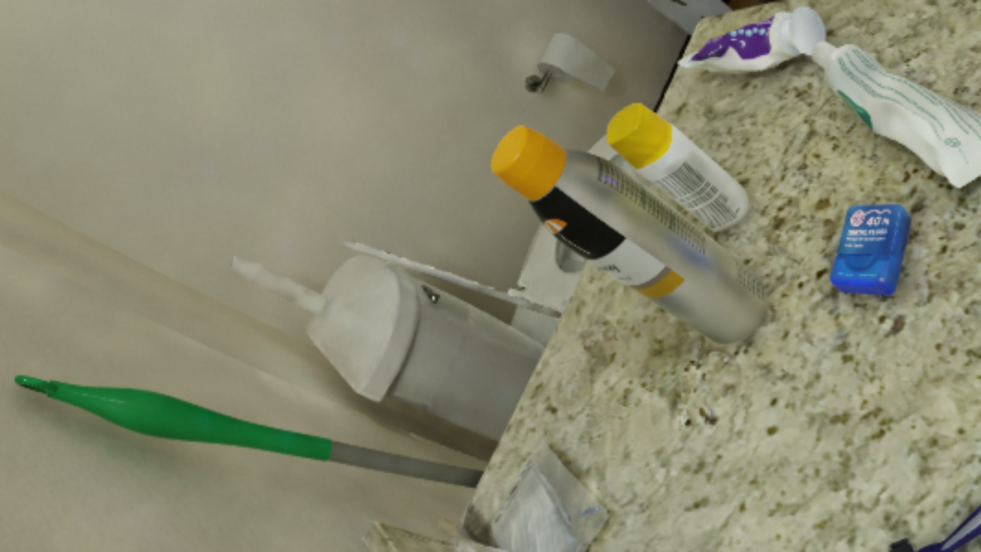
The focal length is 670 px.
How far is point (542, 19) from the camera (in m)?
1.756
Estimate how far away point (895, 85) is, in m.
0.343
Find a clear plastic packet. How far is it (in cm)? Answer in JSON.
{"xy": [560, 516], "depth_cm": 45.6}
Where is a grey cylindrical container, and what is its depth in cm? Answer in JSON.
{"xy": [586, 219], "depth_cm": 33.3}
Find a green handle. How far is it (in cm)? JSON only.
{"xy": [190, 416], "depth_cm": 44.6}
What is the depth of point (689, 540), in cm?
36.8
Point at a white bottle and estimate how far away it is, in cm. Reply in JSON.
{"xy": [707, 179], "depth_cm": 42.3}
